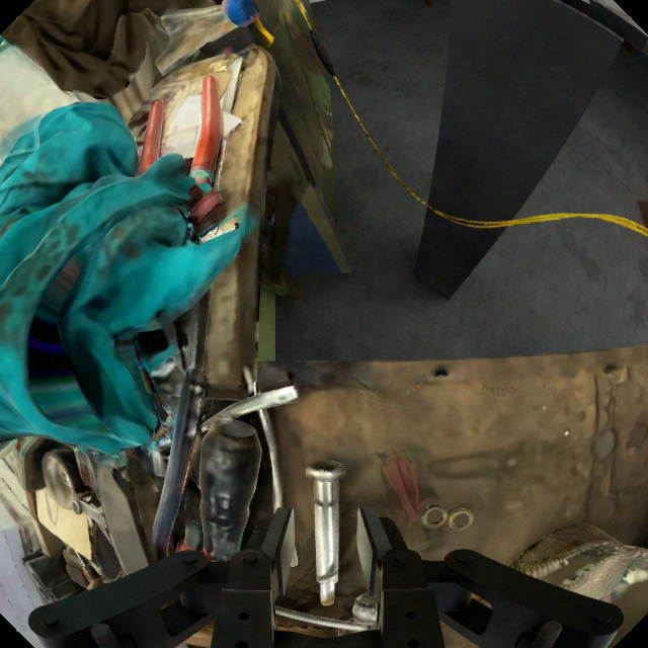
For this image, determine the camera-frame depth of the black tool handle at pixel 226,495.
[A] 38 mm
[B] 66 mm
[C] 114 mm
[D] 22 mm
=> C
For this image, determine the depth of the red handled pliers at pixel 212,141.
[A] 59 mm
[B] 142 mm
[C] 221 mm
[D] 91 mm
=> B
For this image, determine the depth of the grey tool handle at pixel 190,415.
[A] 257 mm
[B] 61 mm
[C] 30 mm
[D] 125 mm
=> D
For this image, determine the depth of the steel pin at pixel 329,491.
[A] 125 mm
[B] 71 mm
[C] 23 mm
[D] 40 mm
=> A
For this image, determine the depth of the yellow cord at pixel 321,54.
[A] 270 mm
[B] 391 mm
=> B
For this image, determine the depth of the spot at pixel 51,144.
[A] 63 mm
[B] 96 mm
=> B
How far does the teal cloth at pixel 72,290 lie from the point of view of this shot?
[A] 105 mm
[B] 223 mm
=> A
